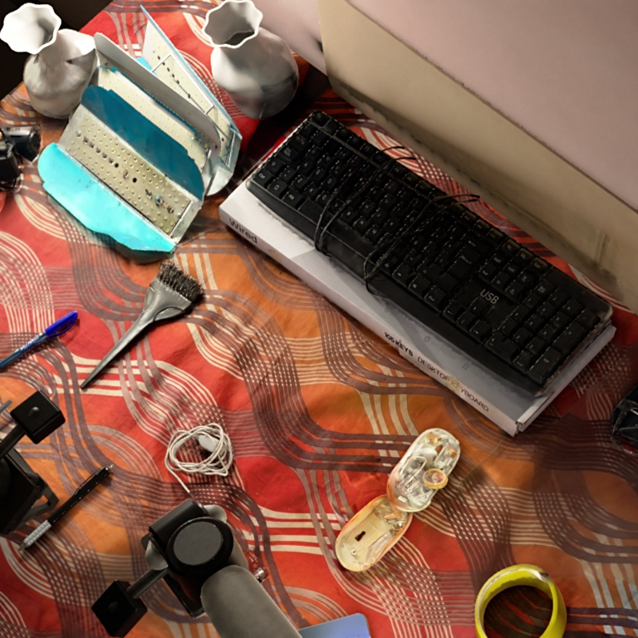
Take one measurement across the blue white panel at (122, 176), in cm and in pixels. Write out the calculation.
True size ~ 15.0 cm
Opposite edges: (84, 225), (161, 128)
Size in the image = sqrt((161 - 84)**2 + (225 - 128)**2) = 124 px
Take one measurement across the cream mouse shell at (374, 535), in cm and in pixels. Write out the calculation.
True size ~ 5.3 cm
Opposite edges: (354, 515), (388, 549)
Size in the image = sqrt((388 - 354)**2 + (549 - 515)**2) = 48 px
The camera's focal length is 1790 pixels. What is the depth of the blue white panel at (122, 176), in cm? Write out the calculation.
Distance = focal length * true size / size in the image = 1790 * 15.0 / 124 = 216.5 cm
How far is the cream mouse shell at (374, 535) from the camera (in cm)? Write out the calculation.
Distance = focal length * true size / size in the image = 1790 * 5.3 / 48 = 197.6 cm
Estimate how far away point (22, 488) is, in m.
1.854
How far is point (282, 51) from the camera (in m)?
2.185
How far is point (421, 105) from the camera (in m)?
2.054
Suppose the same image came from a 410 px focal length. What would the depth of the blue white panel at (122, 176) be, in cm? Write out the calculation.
Distance = focal length * true size / size in the image = 410 * 15.0 / 124 = 49.6 cm
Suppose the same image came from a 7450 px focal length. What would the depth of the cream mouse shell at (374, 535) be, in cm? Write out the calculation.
Distance = focal length * true size / size in the image = 7450 * 5.3 / 48 = 822.6 cm
